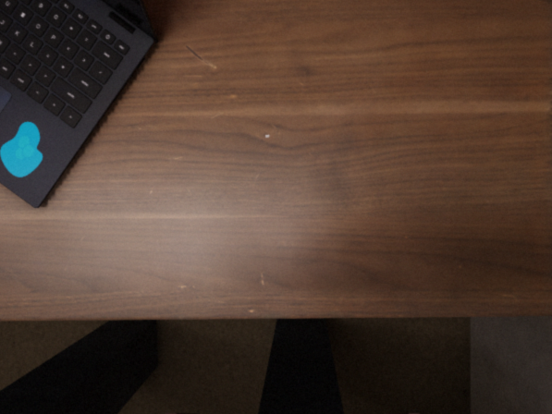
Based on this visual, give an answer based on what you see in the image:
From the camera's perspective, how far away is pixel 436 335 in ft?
4.411

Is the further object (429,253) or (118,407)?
(118,407)

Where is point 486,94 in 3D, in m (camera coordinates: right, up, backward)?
(0.218, 0.116, -0.476)

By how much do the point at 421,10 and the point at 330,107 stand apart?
13.4cm

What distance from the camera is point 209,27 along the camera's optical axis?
0.491m

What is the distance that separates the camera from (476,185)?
47.9cm

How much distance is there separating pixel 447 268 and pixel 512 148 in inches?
5.58

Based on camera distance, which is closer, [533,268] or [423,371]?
[533,268]

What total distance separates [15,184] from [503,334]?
1093mm

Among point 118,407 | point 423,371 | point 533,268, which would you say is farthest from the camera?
point 423,371

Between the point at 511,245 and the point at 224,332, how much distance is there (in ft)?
3.416

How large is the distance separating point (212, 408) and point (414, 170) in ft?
3.807

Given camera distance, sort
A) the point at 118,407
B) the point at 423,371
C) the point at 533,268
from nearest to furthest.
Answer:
the point at 533,268
the point at 118,407
the point at 423,371

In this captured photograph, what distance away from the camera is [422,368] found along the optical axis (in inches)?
53.11

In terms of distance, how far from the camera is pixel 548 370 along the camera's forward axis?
36.04 inches

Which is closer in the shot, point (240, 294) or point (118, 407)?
point (240, 294)

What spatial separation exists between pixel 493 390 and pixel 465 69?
101.2 centimetres

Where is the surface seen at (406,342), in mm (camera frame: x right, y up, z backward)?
(386, -401, -1350)

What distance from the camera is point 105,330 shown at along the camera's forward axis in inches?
50.82

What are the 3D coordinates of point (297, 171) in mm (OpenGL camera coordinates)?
(23, 37, -489)

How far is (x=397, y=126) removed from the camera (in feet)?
1.581

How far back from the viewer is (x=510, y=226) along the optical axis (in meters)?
0.477

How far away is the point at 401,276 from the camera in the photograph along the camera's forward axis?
0.485m
